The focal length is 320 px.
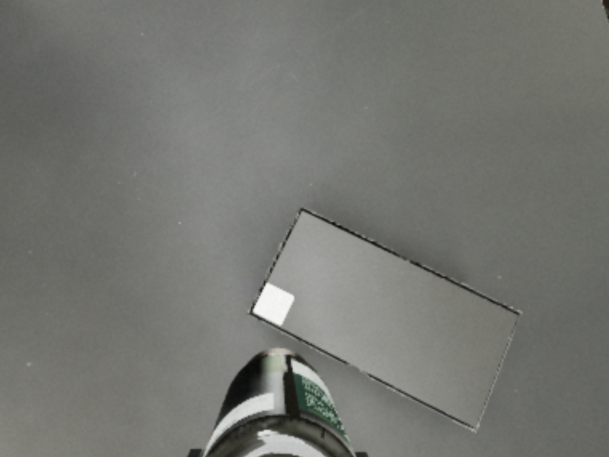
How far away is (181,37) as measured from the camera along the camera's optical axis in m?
0.351

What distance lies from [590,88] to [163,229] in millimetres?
508

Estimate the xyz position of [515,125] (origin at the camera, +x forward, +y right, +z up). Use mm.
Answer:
(374, 235, 119)

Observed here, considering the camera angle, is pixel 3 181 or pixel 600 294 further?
pixel 600 294

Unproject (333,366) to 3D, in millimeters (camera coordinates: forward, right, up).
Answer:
(337, 27, -139)

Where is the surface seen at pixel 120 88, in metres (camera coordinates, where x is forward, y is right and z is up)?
(0.341, -0.214, 0.163)

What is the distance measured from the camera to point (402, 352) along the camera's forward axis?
0.873 ft

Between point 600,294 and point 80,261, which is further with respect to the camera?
point 600,294

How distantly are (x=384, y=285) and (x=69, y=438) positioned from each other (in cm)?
34.3

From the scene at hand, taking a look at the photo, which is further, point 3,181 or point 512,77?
point 512,77

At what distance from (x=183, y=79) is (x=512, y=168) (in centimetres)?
38.5

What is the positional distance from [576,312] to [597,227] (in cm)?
9.4

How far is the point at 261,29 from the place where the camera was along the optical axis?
0.360 metres

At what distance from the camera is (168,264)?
1.086ft

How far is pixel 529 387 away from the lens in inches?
13.83

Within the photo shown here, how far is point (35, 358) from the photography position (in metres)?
0.313

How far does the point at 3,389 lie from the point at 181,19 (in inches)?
17.46

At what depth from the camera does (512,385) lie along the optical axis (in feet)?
1.148

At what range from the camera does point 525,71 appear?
0.380 m

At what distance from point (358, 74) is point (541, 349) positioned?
13.80 inches

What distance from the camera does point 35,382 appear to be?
12.27 inches
